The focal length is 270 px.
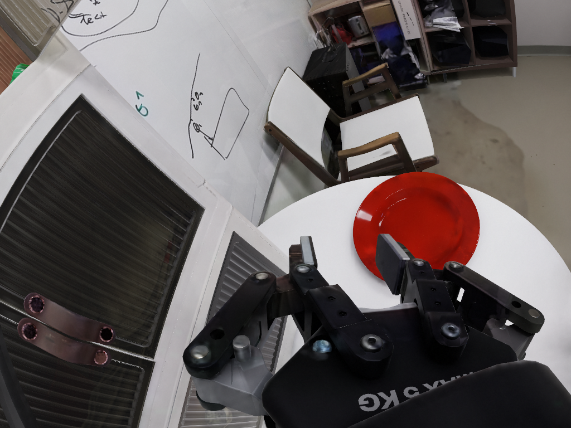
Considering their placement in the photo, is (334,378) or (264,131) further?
(264,131)

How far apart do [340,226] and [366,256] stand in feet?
0.377

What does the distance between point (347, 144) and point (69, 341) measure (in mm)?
1342

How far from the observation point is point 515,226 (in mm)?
405

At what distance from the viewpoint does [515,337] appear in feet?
0.231

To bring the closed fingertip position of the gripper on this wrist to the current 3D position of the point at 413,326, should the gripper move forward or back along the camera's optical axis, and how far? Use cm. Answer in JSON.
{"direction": "back", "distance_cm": 8.6}

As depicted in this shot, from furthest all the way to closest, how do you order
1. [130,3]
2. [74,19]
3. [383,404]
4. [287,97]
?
[287,97] → [130,3] → [74,19] → [383,404]

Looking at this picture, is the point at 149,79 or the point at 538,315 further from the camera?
the point at 149,79

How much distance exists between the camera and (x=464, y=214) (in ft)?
1.501

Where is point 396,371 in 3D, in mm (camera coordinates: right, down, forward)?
(31, 44, 63)

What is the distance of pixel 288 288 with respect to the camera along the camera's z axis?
0.114 meters

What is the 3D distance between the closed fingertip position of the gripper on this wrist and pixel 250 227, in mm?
270

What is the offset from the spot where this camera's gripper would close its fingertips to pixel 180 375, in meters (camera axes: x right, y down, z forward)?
(-0.161, 0.172, 0.105)

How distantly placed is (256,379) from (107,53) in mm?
722

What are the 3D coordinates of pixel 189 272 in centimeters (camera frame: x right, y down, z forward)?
(-11.4, 7.0, 30.9)

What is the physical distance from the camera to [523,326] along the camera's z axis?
7.1cm

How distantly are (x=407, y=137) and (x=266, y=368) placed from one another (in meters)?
1.223

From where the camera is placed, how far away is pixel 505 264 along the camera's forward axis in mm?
385

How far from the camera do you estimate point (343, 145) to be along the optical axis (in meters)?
1.334

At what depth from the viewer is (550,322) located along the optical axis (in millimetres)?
286

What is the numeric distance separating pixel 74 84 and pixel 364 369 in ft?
0.989

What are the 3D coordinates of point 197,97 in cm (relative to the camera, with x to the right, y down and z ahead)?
(-26.4, -34.9, 73.9)

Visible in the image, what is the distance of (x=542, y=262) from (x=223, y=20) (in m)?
1.188

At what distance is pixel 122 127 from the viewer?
9.39 inches

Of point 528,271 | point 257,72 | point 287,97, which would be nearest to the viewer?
point 528,271

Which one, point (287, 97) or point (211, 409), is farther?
point (287, 97)

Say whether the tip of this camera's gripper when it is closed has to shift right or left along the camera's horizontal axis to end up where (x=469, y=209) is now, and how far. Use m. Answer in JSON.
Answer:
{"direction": "right", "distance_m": 0.325}
